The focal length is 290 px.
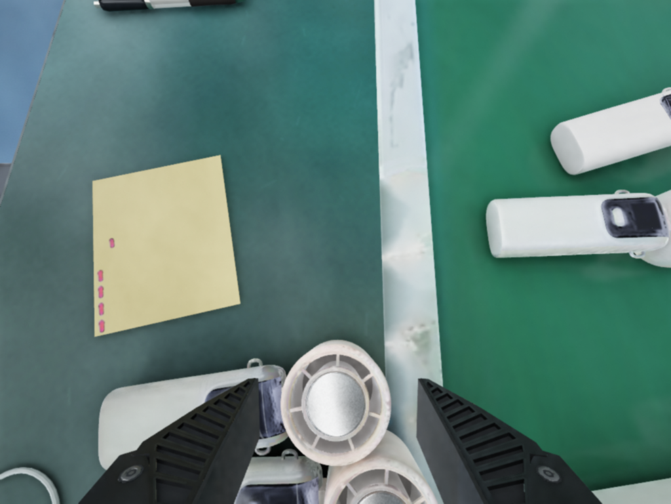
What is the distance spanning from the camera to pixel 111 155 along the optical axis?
9.46 inches

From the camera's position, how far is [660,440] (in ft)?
0.651

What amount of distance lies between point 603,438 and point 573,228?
144 millimetres

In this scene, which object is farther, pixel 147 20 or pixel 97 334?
pixel 147 20

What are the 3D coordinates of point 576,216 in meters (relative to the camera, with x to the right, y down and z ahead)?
(0.166, -0.025, 0.202)

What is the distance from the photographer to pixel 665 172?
0.249 m

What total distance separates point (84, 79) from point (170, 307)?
22.4cm

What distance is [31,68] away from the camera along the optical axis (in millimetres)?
1182

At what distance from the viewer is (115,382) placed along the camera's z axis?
0.648ft

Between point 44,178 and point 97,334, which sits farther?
point 44,178

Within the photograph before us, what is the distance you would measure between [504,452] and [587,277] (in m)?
0.205

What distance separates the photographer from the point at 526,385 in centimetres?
20.7

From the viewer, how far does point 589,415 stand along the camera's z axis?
0.664ft

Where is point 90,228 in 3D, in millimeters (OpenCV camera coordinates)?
(-188, -18, 225)

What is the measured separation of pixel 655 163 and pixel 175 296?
15.94 inches

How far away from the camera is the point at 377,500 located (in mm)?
133

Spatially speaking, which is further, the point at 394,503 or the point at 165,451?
the point at 394,503

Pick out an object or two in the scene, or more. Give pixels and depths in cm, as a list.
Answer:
- white fan (580, 235): 19.9 cm
- yellow paper (151, 252): 21.8 cm
